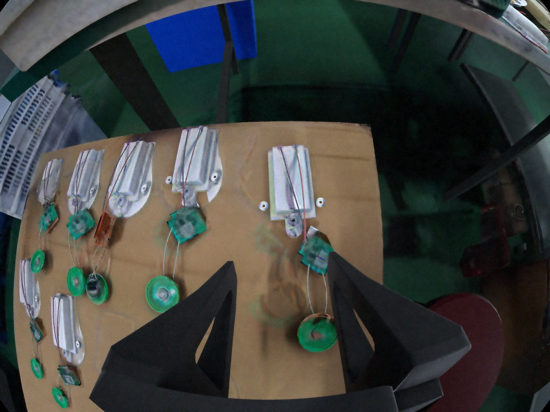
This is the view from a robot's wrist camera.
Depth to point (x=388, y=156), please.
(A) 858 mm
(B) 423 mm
A
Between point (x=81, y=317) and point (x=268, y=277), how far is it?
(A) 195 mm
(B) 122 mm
A
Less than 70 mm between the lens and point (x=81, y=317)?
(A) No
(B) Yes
A
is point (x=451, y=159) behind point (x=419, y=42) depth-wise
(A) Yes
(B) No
B
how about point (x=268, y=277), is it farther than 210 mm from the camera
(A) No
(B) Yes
A
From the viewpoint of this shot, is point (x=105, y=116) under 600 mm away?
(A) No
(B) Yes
A
